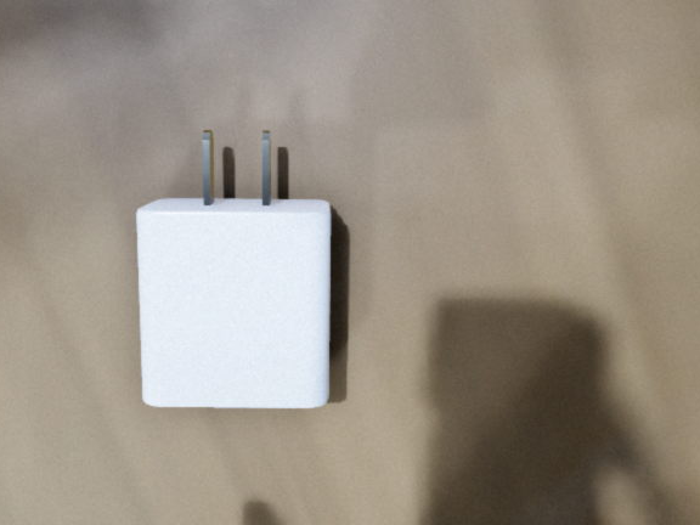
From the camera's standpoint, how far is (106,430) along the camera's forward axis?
0.622 ft

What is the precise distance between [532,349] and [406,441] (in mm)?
39

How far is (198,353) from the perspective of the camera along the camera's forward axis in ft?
0.523

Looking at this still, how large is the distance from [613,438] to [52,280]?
0.144 metres

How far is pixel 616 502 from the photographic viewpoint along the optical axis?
198mm

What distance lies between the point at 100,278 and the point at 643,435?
0.140 metres

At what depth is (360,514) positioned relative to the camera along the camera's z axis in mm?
196

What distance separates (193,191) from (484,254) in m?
0.071

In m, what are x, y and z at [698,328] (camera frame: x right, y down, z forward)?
(0.085, 0.016, 0.191)

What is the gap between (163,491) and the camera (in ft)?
0.634

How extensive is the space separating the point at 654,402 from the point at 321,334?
3.55 inches

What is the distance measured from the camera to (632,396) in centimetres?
19.4

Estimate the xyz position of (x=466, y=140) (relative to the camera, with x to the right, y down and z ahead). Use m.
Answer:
(0.027, -0.029, 0.181)

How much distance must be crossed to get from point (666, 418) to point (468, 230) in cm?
7.0

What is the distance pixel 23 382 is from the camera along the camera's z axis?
0.187m

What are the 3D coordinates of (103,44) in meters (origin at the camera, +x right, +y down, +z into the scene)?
(-0.056, -0.050, 0.173)

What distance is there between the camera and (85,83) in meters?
0.175

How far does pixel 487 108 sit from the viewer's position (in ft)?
0.589

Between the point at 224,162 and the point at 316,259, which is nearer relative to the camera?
the point at 316,259

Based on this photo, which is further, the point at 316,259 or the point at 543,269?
the point at 543,269
